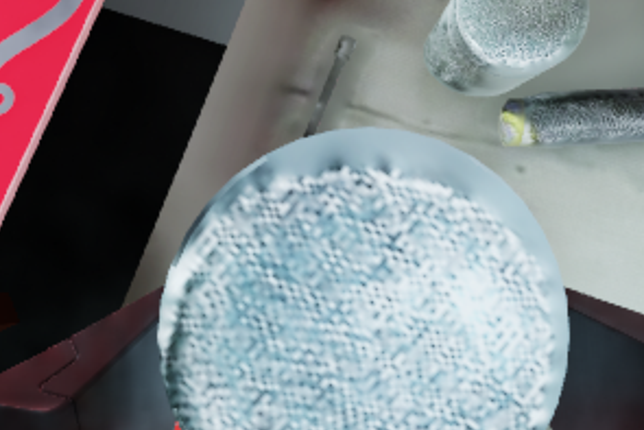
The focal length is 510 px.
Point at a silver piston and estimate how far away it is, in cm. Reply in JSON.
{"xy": [398, 260], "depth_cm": 7.4}
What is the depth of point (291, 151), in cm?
7.6
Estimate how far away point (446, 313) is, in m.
0.075
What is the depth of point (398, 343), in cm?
7.4
